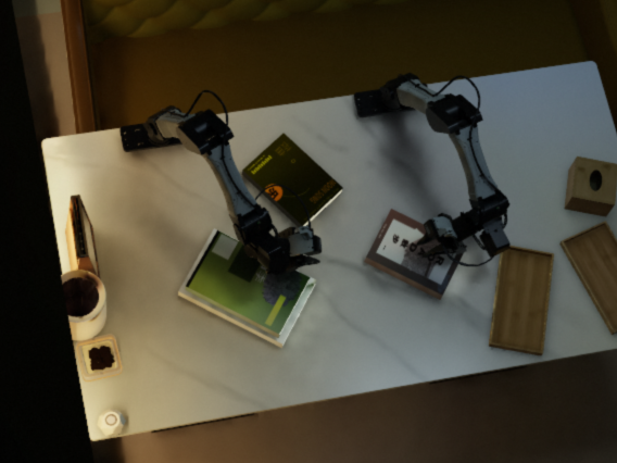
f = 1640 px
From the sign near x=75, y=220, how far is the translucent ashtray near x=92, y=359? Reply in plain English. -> 1.1 feet
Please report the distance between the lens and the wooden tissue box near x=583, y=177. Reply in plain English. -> That's 13.8 feet.
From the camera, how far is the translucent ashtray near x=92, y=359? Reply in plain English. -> Around 13.0 feet.
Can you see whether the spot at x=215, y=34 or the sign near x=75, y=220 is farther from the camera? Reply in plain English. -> The spot at x=215, y=34 is the more distant one.
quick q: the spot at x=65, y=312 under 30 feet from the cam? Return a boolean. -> True
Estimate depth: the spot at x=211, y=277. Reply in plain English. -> About 13.3 feet from the camera.
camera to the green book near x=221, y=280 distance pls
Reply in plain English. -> Around 13.3 feet.
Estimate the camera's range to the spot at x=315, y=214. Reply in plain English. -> It's about 13.7 feet away.
